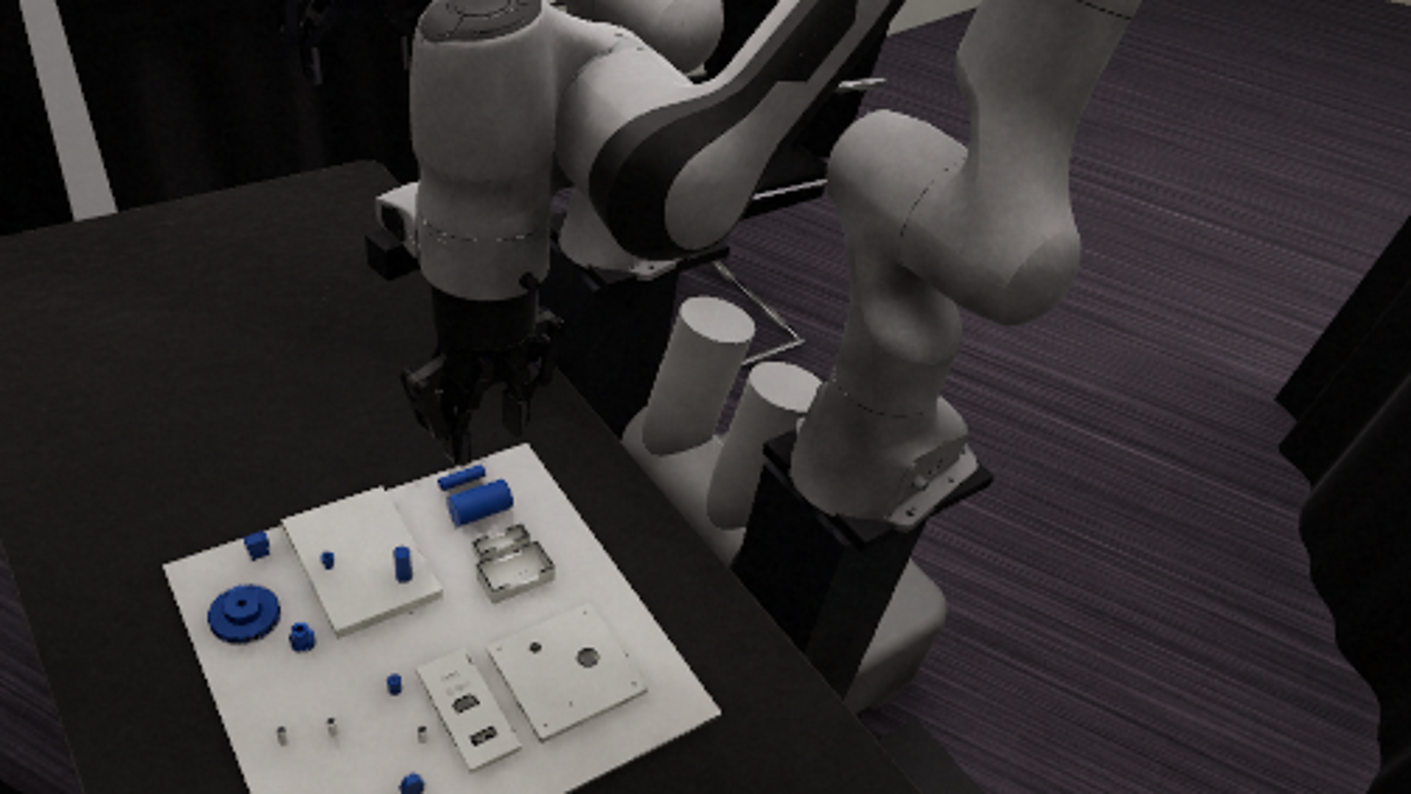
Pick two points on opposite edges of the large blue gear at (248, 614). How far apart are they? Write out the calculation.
True span ≈ 6.3 cm
Edge pixels: (207, 614), (279, 614)
Apparent span = 279 - 207 = 72 px
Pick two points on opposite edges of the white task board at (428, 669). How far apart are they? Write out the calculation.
True span ≈ 38.2 cm
Edge pixels: (233, 746), (633, 590)
Apparent span = sqrt((633 - 233)^2 + (746 - 590)^2) = 429 px
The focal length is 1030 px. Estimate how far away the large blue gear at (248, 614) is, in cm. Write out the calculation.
Distance = focal length * true span / apparent span = 1030 * 6.3 / 72 = 90.1 cm
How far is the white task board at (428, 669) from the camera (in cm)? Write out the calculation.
Distance = focal length * true span / apparent span = 1030 * 38.2 / 429 = 91.7 cm
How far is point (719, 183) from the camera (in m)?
0.599
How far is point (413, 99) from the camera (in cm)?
61.0
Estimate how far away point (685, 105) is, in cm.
58.8
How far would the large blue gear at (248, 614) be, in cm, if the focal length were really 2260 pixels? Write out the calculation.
Distance = focal length * true span / apparent span = 2260 * 6.3 / 72 = 197.8 cm
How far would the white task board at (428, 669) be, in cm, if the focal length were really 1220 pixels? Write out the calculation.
Distance = focal length * true span / apparent span = 1220 * 38.2 / 429 = 108.6 cm
